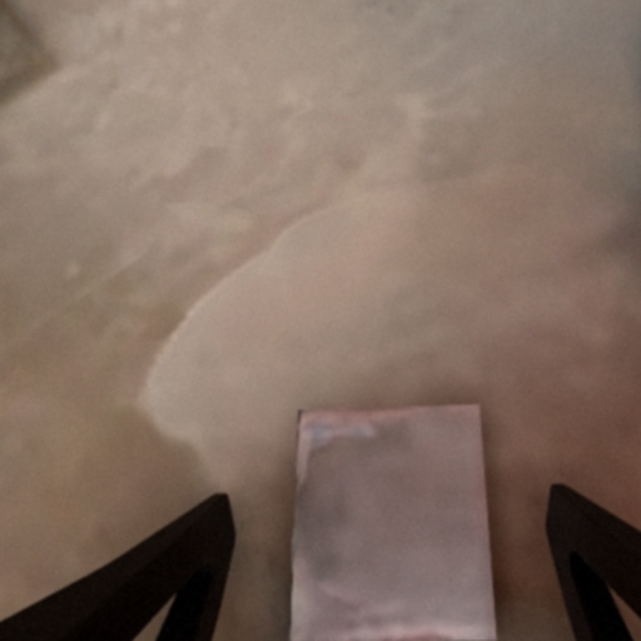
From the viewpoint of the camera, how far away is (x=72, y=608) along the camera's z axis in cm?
6.7

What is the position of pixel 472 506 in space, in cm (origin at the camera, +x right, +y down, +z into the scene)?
(4.1, 4.9, 11.1)

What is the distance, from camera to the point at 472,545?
0.11m

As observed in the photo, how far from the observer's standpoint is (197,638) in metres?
0.09

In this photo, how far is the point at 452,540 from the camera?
0.360 ft

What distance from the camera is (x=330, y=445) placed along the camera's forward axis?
0.12 m

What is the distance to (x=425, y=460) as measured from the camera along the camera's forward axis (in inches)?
4.62

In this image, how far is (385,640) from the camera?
106mm

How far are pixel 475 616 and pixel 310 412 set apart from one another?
0.07 meters

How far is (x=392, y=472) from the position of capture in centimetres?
11.8

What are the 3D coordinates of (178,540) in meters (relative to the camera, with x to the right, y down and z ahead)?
(-0.024, 0.040, 0.087)

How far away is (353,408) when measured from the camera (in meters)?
0.13

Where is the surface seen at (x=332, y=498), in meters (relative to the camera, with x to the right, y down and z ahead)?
(0.005, 0.047, 0.119)
